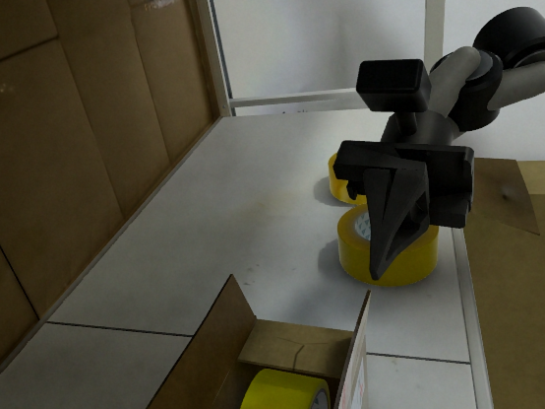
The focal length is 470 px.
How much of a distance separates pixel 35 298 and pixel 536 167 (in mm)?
1066

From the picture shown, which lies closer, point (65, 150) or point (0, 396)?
point (0, 396)

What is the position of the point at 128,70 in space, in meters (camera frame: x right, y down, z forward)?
(-0.257, -0.238, 0.826)

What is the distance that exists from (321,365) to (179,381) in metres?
0.098

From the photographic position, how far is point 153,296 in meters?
0.586

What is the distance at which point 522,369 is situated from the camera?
1.261 m

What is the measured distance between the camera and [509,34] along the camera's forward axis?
0.408 meters

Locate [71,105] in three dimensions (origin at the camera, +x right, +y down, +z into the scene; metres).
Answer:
(-0.291, -0.142, 0.666)

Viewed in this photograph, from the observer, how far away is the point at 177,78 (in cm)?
100.8

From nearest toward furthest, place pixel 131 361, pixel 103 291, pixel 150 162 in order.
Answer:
pixel 131 361
pixel 103 291
pixel 150 162

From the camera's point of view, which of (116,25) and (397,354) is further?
(116,25)

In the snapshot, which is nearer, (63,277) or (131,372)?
(131,372)

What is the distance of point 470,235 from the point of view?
1090mm

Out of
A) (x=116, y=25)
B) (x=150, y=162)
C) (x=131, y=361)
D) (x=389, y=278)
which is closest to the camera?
(x=131, y=361)

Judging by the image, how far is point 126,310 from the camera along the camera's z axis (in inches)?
22.37

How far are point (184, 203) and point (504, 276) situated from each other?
797mm

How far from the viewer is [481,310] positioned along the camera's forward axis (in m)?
1.194

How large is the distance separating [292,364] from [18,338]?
15.53 inches

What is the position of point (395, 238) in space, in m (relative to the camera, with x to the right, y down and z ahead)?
(0.097, 0.026, 0.369)

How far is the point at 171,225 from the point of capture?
73.2 centimetres

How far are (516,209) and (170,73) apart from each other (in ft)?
2.464

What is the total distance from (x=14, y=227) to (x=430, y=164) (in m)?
0.471

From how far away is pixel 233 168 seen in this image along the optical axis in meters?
0.884
